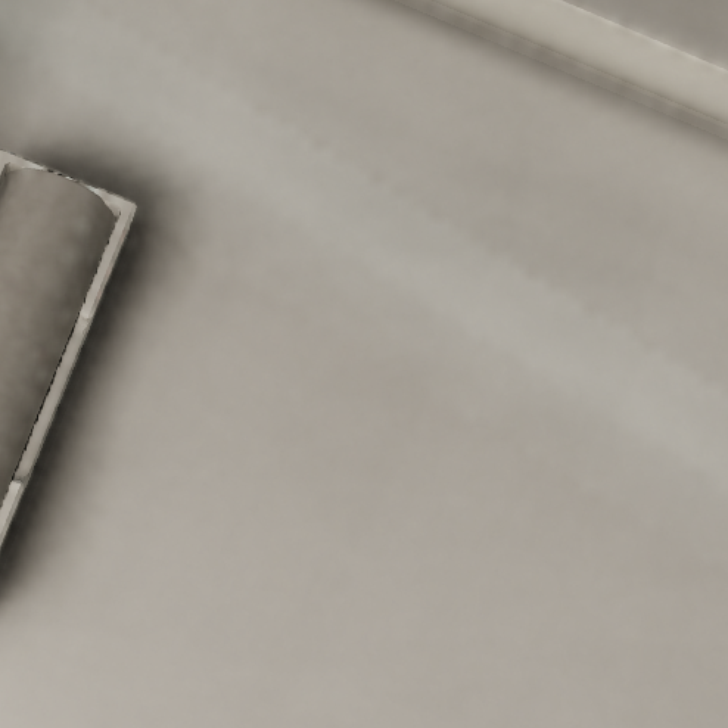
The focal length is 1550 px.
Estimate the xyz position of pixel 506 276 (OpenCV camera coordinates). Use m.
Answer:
(0.019, -0.012, 0.216)

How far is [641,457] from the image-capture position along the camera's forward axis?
214mm

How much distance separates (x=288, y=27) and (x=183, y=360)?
0.166 feet

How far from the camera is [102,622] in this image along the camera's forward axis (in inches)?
7.48

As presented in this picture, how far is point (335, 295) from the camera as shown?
0.684 ft

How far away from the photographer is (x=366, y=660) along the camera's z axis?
198 mm

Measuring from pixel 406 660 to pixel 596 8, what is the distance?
91mm

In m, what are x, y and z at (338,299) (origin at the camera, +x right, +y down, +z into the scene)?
(-0.004, -0.009, 0.209)

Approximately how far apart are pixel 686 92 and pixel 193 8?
0.070 m

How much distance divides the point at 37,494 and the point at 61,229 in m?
0.034

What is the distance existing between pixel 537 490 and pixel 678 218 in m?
0.046

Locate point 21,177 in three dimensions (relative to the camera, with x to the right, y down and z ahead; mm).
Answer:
(-42, -23, 188)

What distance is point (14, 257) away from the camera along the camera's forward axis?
0.183 metres

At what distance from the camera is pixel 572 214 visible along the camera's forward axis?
0.724 feet

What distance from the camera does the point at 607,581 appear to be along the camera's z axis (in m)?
0.209

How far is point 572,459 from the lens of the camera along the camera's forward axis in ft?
0.694

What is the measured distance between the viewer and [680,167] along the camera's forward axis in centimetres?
22.7

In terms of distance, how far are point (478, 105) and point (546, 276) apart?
0.086ft
